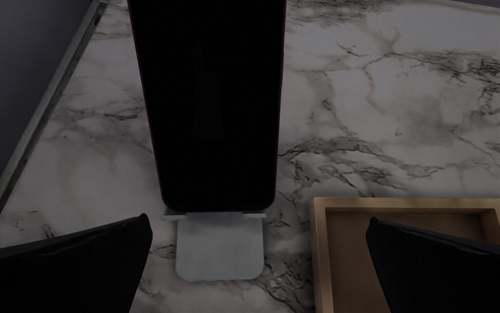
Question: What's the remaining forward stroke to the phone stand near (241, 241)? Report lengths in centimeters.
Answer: 7.7 centimeters

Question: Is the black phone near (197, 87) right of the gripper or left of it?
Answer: left

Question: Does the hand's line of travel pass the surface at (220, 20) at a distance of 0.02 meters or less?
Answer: no

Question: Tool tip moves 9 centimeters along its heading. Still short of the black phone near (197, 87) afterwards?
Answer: no

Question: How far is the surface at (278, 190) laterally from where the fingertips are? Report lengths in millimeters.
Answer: 22 millimeters right

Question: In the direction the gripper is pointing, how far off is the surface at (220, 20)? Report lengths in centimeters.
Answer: 7.5 centimeters

